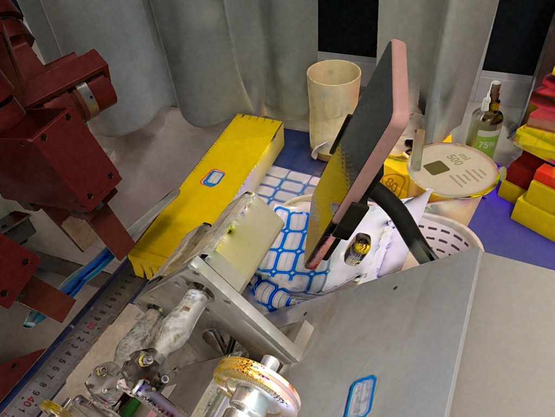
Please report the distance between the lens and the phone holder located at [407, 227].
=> 34.0 centimetres
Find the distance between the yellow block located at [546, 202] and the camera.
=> 60.0 centimetres
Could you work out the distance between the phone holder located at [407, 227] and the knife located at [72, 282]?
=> 31.7 centimetres
